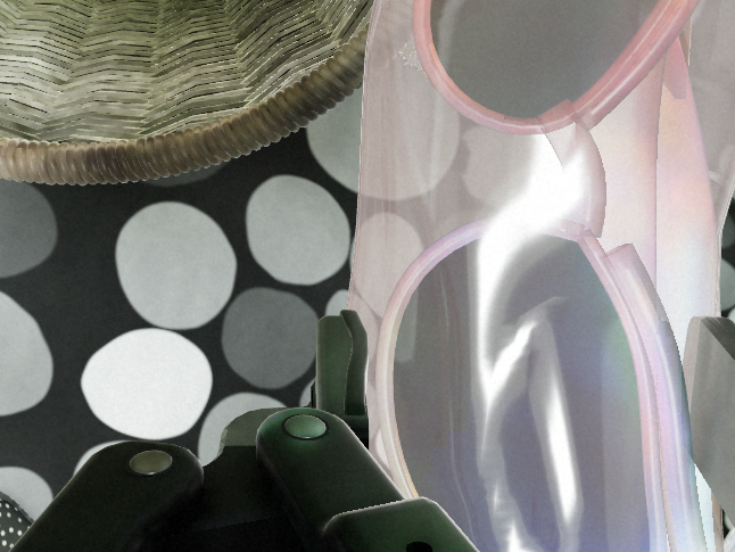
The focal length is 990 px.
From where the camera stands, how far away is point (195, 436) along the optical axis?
0.65 m

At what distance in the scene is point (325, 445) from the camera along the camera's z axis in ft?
0.38

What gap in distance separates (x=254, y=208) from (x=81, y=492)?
1.698ft

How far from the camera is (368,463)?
0.11m

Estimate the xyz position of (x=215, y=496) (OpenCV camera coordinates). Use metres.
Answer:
(-0.018, 0.026, 0.117)

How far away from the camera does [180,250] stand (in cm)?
62.2

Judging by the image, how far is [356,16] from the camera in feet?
1.02

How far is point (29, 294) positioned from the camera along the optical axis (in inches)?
23.73

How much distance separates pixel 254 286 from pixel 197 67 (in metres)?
0.30

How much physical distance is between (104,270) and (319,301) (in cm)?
13.7

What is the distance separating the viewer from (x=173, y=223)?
24.29 inches

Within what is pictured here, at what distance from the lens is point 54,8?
41.8 centimetres

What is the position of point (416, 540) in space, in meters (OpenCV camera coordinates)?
(0.005, 0.025, 0.095)

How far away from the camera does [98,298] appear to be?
611 mm

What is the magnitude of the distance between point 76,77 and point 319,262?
282 mm

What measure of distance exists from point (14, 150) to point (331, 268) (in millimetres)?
353

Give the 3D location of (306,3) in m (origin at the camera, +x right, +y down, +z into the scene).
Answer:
(-0.022, -0.100, 0.361)
